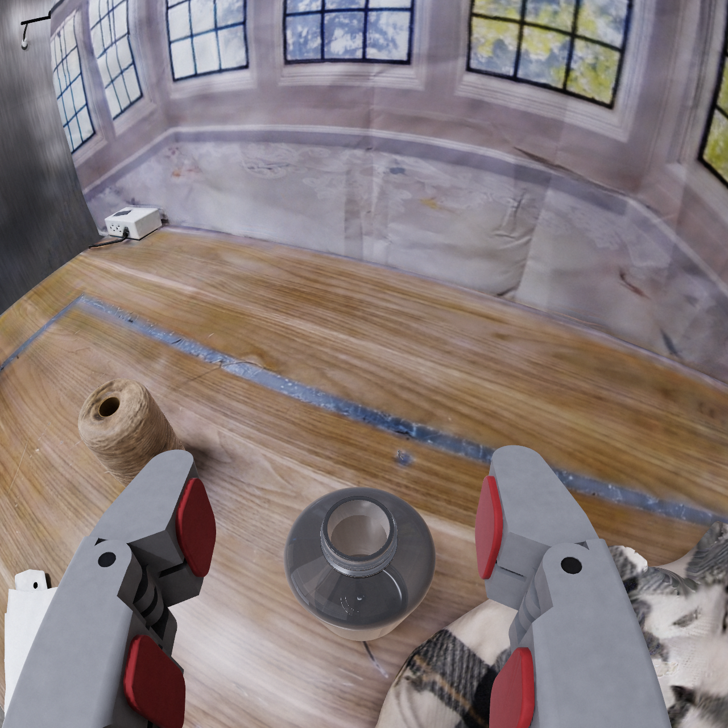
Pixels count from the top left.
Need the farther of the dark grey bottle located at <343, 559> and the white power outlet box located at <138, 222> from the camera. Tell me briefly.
The white power outlet box is more distant.
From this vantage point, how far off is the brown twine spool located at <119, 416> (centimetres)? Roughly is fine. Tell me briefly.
Maybe 23 cm.
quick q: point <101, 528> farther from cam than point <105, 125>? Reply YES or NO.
NO
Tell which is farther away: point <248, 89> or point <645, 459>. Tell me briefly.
Point <248, 89> is deeper.
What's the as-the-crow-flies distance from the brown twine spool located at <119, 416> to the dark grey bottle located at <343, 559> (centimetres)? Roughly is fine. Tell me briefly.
The distance is about 20 cm.
